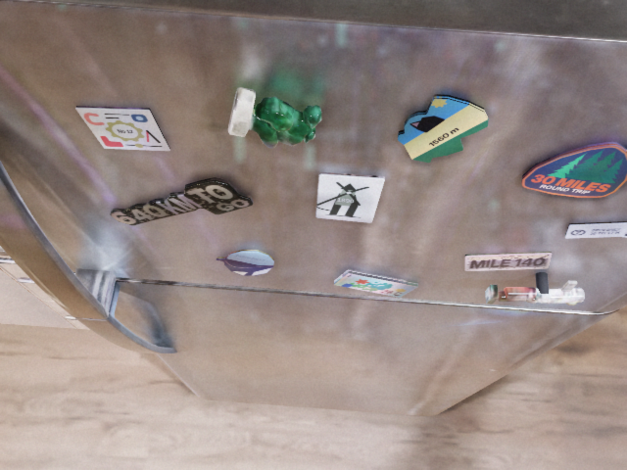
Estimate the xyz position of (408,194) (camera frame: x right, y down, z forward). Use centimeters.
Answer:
(8.1, -3.5, 51.3)

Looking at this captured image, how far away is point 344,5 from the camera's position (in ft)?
1.106

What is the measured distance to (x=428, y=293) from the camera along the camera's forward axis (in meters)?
0.750

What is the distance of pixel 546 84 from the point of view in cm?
36.9

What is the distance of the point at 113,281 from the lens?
0.766 m

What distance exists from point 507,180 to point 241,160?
0.215 metres

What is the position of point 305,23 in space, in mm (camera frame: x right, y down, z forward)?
(-5, -119, 335)

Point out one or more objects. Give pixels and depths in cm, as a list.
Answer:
- oval magnet (257, 258): 66.9 cm
- rectangular magnet (505, 260): 62.9 cm
- long dark magnet (198, 197): 53.5 cm
- small white magnet (117, 128): 44.4 cm
- striped magnet (442, 119): 40.4 cm
- green figurine magnet (243, 117): 38.6 cm

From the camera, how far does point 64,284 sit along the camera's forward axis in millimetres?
643

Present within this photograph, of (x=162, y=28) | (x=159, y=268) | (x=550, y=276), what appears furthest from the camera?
(x=159, y=268)

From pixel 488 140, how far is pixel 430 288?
0.332 meters

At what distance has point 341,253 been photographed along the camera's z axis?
0.647 meters

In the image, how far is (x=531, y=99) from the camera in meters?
0.383

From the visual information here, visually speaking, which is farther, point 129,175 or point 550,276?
point 550,276

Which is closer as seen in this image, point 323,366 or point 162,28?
point 162,28

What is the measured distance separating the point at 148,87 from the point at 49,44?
6.4cm

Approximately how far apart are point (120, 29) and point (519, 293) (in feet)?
1.594

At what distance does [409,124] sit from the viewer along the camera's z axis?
0.412 meters
